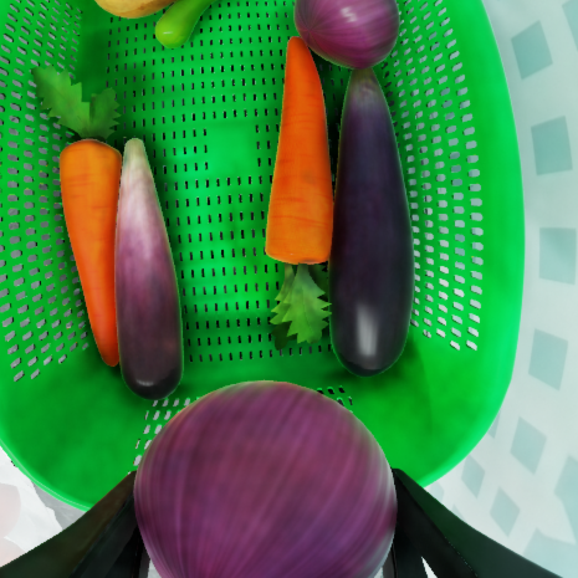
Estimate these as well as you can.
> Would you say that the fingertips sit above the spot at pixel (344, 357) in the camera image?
No.
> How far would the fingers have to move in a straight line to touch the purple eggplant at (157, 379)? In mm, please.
Around 114mm, I'd say.
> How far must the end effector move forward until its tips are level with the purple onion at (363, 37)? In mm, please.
121mm from the fingertips.
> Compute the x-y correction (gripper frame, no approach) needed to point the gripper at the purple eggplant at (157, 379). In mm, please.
It's 59mm left and 26mm down.
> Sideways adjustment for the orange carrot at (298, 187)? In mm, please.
Maybe 19mm right.
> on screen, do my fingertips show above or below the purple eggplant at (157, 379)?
In the image, the fingertips are below the purple eggplant at (157, 379).
